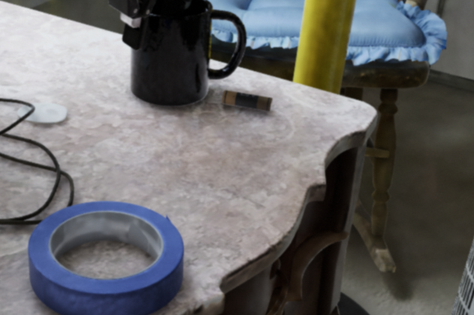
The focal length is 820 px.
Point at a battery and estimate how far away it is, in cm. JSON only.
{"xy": [242, 100], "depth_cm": 81.6}
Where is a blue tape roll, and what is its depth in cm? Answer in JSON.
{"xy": [46, 271], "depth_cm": 54.1}
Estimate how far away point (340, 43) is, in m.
1.028
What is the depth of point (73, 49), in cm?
94.6
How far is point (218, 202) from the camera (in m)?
0.668
